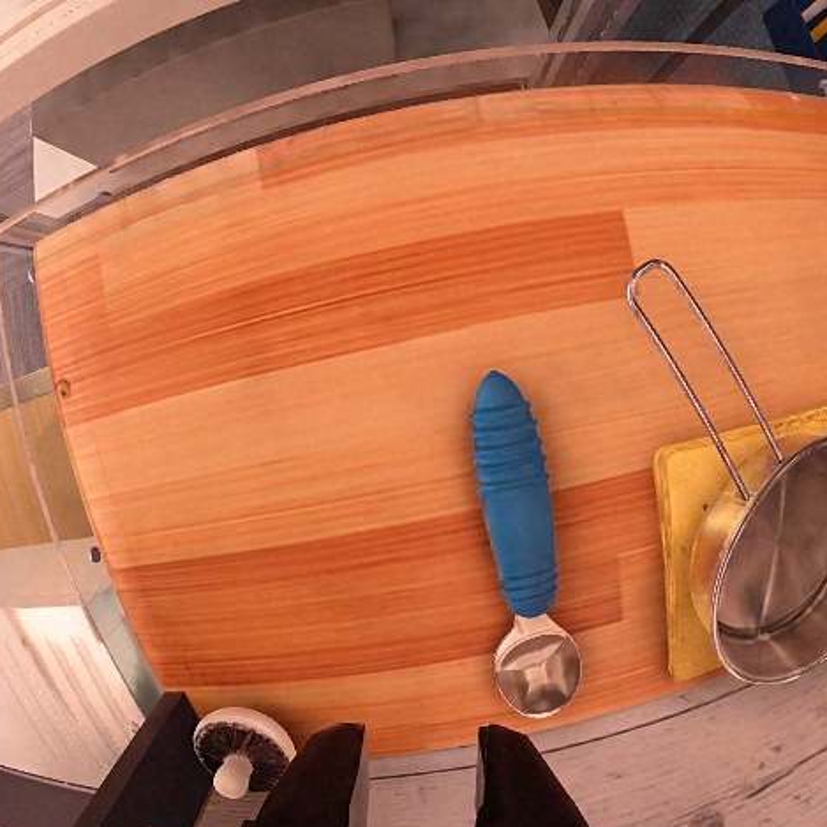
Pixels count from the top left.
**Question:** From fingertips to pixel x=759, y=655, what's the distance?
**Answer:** 0.152 metres

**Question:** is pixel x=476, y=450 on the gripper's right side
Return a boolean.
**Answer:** true

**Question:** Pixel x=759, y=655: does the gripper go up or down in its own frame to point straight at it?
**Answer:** down

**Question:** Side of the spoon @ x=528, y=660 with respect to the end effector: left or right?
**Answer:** right

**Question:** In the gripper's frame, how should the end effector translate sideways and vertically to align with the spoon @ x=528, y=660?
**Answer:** 0.040 metres to the right, 0.018 metres down

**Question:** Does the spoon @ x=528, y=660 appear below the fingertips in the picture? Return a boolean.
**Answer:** false

